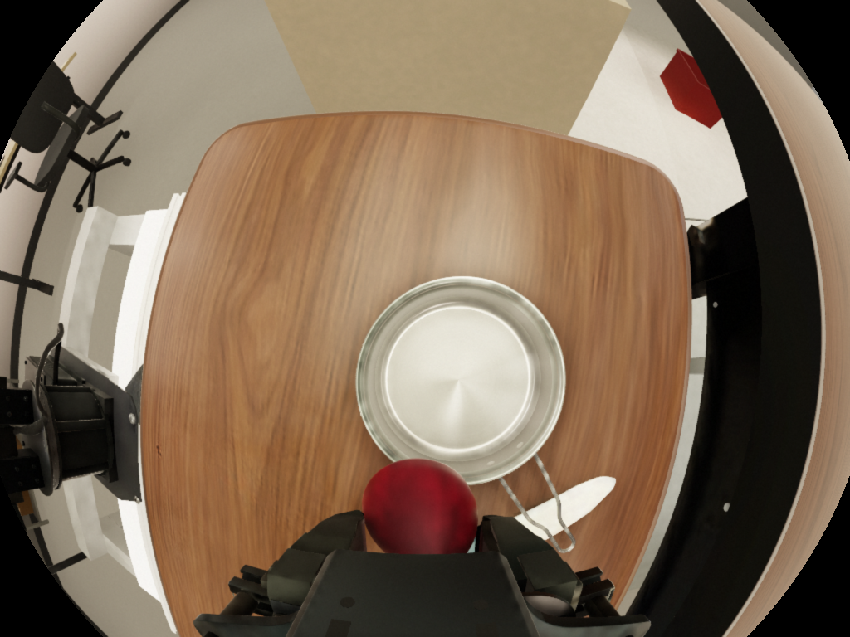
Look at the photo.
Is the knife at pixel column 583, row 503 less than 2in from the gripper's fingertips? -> No
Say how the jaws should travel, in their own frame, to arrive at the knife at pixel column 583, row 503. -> Right: 3.8in, down: 1.0in, forward: 2.2in
